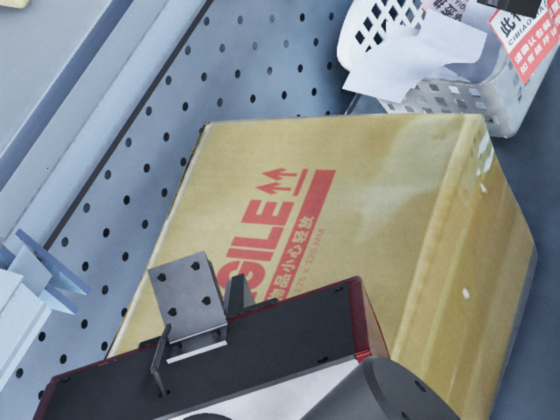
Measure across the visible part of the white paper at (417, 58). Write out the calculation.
Real size ~ 8.5 cm
Opposite edges: (366, 94), (467, 24)
Size in pixels = sqrt((467 - 366)**2 + (94 - 24)**2) = 123 px
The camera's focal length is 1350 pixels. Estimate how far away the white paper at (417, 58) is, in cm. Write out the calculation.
Depth = focal length * real size / size in pixels = 1350 * 8.5 / 123 = 93.3 cm
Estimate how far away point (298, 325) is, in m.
0.564
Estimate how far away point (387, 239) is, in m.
0.713
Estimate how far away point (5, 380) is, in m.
0.322
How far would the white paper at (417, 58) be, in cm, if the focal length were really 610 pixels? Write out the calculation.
Depth = focal length * real size / size in pixels = 610 * 8.5 / 123 = 42.2 cm
